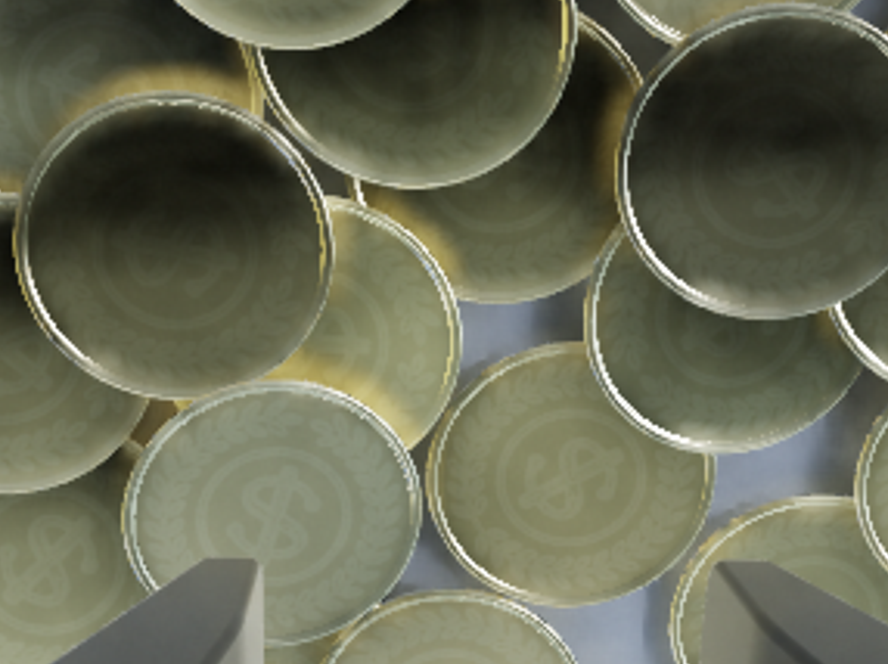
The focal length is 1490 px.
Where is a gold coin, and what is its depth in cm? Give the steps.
Position in the image: (293, 510)
Opposite edges: (146, 447), (406, 566)
Span in the image = √((406 − 146)² + (566 − 447)²) = 286 px
Actual span ≈ 3.3 cm
Distance = focal length × actual span / span in the image = 1490 × 3.3 / 286 = 17.2 cm
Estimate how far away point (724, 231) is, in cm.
15.9
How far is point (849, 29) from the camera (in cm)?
15.1
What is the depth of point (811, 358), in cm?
16.8
